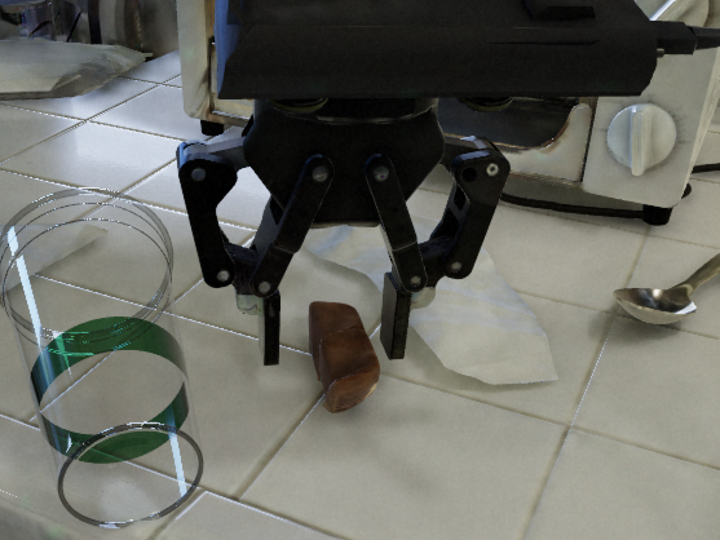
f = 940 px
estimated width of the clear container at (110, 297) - 6.6 cm
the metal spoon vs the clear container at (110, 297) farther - the metal spoon
